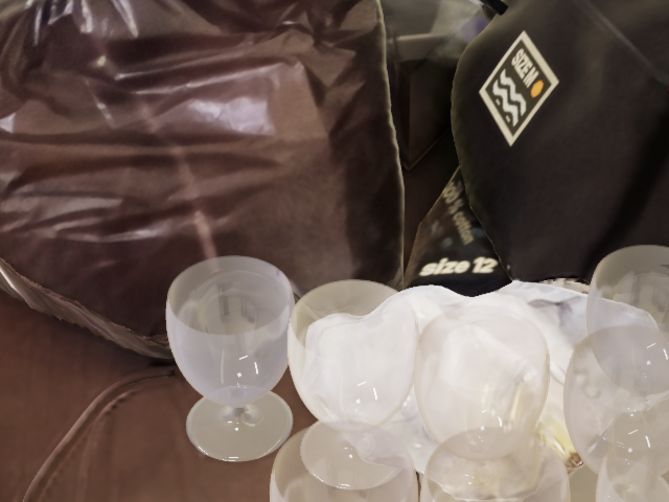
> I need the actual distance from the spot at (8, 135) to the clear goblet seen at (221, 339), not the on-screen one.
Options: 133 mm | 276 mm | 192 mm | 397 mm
192 mm
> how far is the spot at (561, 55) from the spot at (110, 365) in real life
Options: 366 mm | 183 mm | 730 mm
366 mm
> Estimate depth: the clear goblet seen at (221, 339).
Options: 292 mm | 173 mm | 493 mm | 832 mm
832 mm
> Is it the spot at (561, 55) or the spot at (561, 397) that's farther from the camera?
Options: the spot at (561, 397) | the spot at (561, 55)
the spot at (561, 55)
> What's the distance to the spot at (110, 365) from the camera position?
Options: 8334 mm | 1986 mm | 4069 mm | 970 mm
970 mm
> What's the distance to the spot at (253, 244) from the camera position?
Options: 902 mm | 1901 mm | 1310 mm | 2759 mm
902 mm
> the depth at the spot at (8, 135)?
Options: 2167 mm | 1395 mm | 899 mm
899 mm
